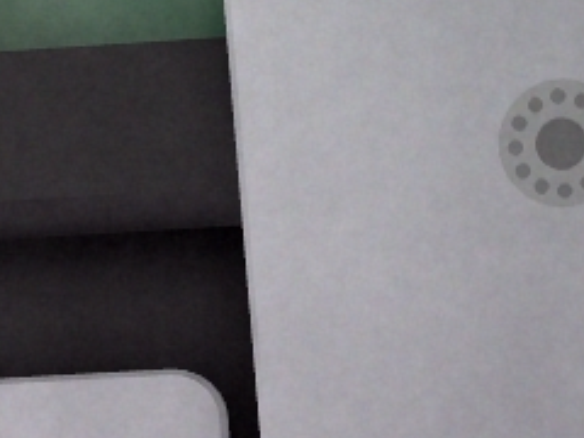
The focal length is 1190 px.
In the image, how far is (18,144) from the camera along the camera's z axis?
0.461ft

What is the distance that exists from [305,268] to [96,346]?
0.129ft

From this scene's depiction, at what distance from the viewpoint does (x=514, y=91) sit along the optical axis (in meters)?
0.13

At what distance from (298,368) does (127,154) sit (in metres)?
0.03

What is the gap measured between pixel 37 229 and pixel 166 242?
0.056 feet

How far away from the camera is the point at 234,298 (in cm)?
16.0

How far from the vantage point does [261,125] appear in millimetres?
135

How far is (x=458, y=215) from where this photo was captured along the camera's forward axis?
0.438 ft

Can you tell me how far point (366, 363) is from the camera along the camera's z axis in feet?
0.44

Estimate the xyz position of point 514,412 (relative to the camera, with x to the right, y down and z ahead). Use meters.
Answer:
(0.025, 0.022, 0.133)

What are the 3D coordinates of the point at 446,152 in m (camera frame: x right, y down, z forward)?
(0.017, -0.007, 0.134)

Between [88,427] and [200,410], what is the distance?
15 millimetres

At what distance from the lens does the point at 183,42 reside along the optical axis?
0.14 metres

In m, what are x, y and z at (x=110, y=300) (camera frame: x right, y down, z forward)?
(-0.024, 0.011, 0.161)

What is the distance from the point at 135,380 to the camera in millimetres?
155

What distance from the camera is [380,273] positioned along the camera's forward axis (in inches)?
5.27
